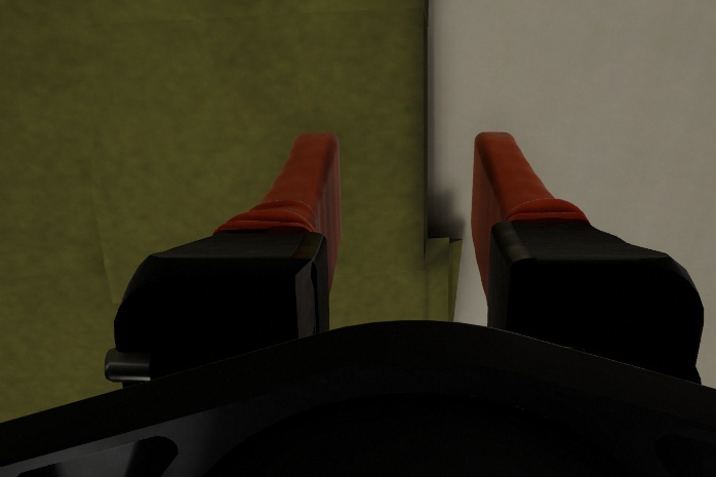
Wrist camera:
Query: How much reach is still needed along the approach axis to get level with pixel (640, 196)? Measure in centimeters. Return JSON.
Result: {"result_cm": 4.7}
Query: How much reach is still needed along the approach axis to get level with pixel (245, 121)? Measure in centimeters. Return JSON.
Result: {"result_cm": 2.9}
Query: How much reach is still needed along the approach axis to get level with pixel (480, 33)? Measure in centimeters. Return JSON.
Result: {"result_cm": 4.0}
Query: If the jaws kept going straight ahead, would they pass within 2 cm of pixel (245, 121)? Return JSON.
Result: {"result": false}
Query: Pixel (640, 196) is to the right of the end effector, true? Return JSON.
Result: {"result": true}
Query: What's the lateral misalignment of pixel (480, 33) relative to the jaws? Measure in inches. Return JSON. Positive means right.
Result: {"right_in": 0.7}
